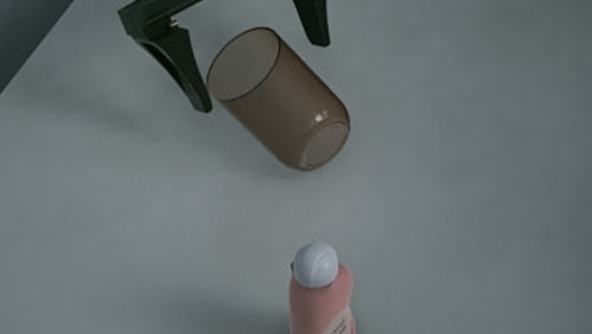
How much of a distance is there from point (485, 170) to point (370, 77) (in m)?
0.125

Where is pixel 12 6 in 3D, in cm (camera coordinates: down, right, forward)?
(-13.9, -24.7, 138.8)

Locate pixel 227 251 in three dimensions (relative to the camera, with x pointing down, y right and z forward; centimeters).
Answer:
(6.0, -4.9, 113.3)

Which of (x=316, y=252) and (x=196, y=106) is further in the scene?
(x=196, y=106)

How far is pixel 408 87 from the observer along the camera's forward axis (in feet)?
4.029

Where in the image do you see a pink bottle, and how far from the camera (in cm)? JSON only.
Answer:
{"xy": [313, 284], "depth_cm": 98.5}

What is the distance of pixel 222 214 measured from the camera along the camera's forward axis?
3.789ft

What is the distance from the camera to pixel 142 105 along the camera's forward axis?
1227 millimetres

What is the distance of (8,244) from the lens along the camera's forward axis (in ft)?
3.755

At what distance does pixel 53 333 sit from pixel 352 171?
0.816 ft

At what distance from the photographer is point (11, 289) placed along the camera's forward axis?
44.05 inches

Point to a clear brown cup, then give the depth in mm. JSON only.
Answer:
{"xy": [292, 119], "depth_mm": 1132}

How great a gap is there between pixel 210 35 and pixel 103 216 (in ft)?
0.640

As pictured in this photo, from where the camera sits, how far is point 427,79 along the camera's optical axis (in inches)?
48.54

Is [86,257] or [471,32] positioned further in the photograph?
[471,32]

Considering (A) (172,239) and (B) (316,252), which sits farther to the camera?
(A) (172,239)

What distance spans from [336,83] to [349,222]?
0.446 ft

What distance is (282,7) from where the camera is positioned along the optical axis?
4.230ft

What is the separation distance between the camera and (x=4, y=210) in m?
1.165
